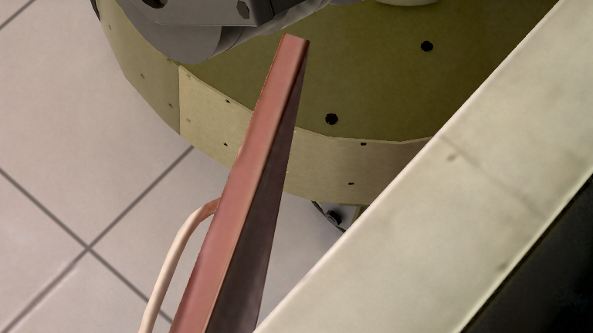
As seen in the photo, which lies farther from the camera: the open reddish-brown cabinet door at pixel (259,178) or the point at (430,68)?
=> the point at (430,68)
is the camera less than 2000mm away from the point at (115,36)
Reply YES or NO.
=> YES
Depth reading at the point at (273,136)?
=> 708mm
